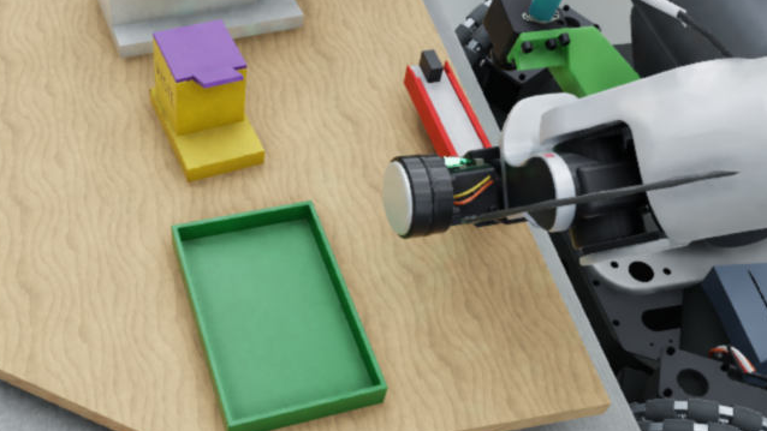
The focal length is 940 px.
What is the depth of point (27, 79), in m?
0.614
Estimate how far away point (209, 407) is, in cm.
48.2
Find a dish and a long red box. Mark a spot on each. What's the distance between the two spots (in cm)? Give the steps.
Dish: pixel (299, 367), depth ≈ 49.8 cm
Long red box: pixel (441, 142), depth ≈ 57.6 cm
Offset in the image plane ≈ 15.3 cm
Depth offset = 57.6 - 49.8 = 7.8 cm
Straight-line distance = sqrt(offset in the image plane^2 + depth offset^2) = sqrt(15.3^2 + 7.8^2) = 17.2 cm
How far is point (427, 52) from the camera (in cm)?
60.7
